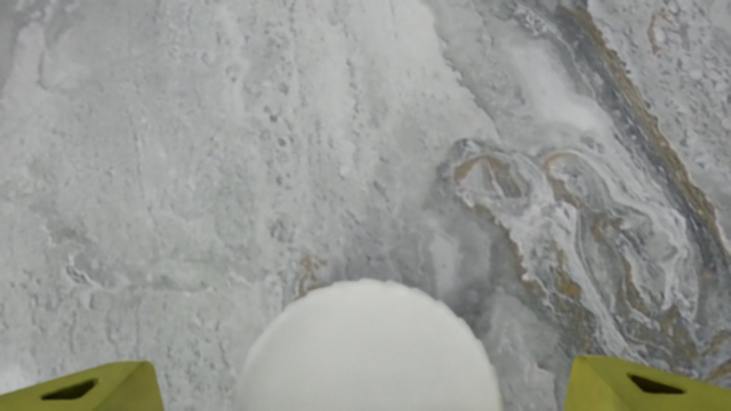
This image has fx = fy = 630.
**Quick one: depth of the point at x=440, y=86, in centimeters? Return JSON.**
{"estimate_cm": 19.4}

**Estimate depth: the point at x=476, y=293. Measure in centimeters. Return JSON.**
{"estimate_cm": 17.8}

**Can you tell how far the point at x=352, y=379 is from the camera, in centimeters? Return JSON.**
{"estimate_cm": 9.4}

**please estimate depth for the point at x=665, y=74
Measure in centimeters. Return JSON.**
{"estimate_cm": 19.4}

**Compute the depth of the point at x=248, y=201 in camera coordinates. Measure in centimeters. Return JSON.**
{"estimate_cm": 18.5}

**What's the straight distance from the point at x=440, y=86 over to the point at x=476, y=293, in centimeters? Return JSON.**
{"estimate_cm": 6.5}

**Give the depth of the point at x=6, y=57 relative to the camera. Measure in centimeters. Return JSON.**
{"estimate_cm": 19.7}

